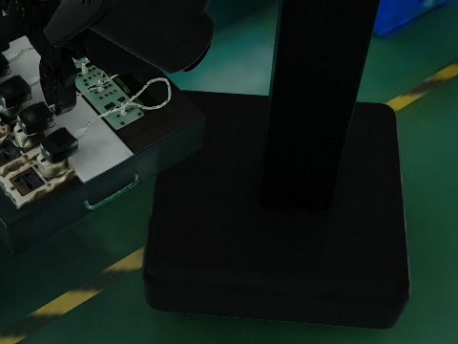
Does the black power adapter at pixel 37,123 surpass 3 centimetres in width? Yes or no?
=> Yes
